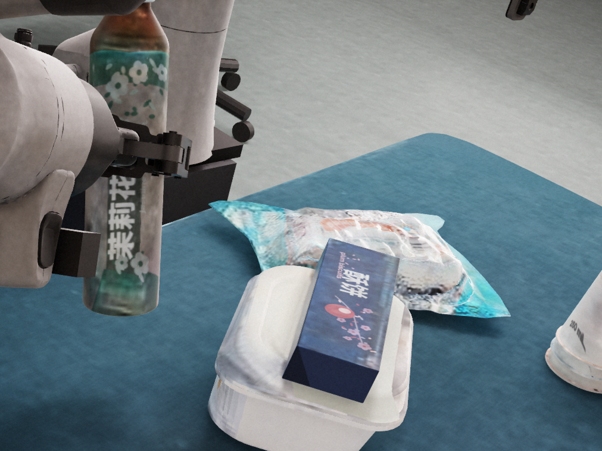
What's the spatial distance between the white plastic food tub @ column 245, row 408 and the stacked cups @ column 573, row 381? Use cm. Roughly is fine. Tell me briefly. Somewhere around 36 cm.
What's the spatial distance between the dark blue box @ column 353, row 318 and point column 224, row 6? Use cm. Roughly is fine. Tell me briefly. Somewhere around 46 cm.
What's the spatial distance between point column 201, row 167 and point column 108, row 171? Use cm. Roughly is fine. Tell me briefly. Somewhere around 54 cm.
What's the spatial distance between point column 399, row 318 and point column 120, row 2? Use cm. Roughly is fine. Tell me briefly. Somewhere around 45 cm.
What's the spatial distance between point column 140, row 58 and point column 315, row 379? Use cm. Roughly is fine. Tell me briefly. Somewhere around 24 cm.
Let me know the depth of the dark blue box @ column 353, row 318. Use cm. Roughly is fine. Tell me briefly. Looks like 88 cm.
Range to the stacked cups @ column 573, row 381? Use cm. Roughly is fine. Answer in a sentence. It's 109 cm away.
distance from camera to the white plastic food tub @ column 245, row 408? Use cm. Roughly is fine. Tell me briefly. Maybe 87 cm.
